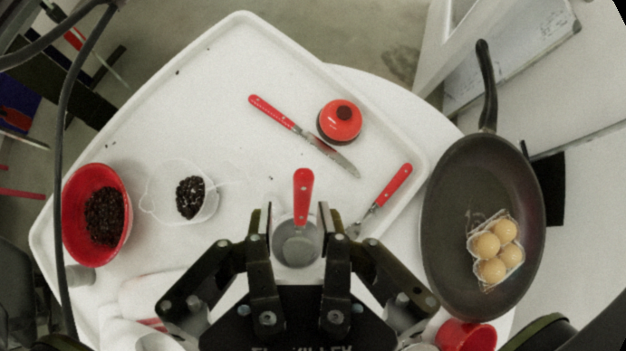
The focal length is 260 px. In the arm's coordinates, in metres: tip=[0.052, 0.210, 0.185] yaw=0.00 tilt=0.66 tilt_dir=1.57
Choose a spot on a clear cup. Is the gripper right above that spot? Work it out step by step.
Clear cup: pixel (162, 201)
Going straight down, the gripper lands at: (290, 218)
Error right in the picture ≈ -0.175 m
Error up in the picture ≈ 0.019 m
Picture right, in the arm's axes = (cos(yaw), sin(yaw)) = (cos(0.00), sin(0.00)) = (1.000, 0.000)
Picture up, in the arm's axes = (-sin(yaw), cos(yaw)) = (0.000, 1.000)
Move = error right × picture right + error up × picture up = -0.175 × (1.000, 0.000) + 0.019 × (0.000, 1.000) = (-0.175, 0.019) m
Target = tip + move = (0.052, 0.210) + (-0.175, 0.019) = (-0.123, 0.229) m
Length of the move = √((-0.175)² + 0.019²) = 0.176 m
Lined up (within 0.02 m)? 0.176 ≥ 0.02, so no
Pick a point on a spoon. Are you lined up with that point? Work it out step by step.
Spoon: pixel (303, 187)
Going straight down, the gripper lands at: (290, 218)
Error right in the picture ≈ 0.008 m
Error up in the picture ≈ 0.021 m
Picture right, in the arm's axes = (cos(yaw), sin(yaw)) = (cos(0.00), sin(0.00)) = (1.000, 0.000)
Picture up, in the arm's axes = (-sin(yaw), cos(yaw)) = (0.000, 1.000)
Move = error right × picture right + error up × picture up = 0.008 × (1.000, 0.000) + 0.021 × (0.000, 1.000) = (0.008, 0.021) m
Target = tip + move = (0.052, 0.210) + (0.008, 0.021) = (0.060, 0.231) m
Length of the move = √(0.008² + 0.021²) = 0.022 m
Lined up (within 0.02 m)? 0.022 ≥ 0.02, so no
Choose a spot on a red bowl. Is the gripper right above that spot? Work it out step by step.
Red bowl: pixel (81, 178)
Going straight down, the gripper lands at: (290, 218)
Error right in the picture ≈ -0.347 m
Error up in the picture ≈ 0.052 m
Picture right, in the arm's axes = (cos(yaw), sin(yaw)) = (cos(0.00), sin(0.00)) = (1.000, 0.000)
Picture up, in the arm's axes = (-sin(yaw), cos(yaw)) = (0.000, 1.000)
Move = error right × picture right + error up × picture up = -0.347 × (1.000, 0.000) + 0.052 × (0.000, 1.000) = (-0.347, 0.052) m
Target = tip + move = (0.052, 0.210) + (-0.347, 0.052) = (-0.295, 0.262) m
Length of the move = √((-0.347)² + 0.052²) = 0.351 m
Lined up (within 0.02 m)? 0.351 ≥ 0.02, so no
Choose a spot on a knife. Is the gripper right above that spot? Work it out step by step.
Knife: pixel (271, 111)
Going straight down, the gripper lands at: (290, 218)
Error right in the picture ≈ -0.029 m
Error up in the picture ≈ 0.158 m
Picture right, in the arm's axes = (cos(yaw), sin(yaw)) = (cos(0.00), sin(0.00)) = (1.000, 0.000)
Picture up, in the arm's axes = (-sin(yaw), cos(yaw)) = (0.000, 1.000)
Move = error right × picture right + error up × picture up = -0.029 × (1.000, 0.000) + 0.158 × (0.000, 1.000) = (-0.029, 0.158) m
Target = tip + move = (0.052, 0.210) + (-0.029, 0.158) = (0.023, 0.368) m
Length of the move = √((-0.029)² + 0.158²) = 0.161 m
Lined up (within 0.02 m)? 0.161 ≥ 0.02, so no
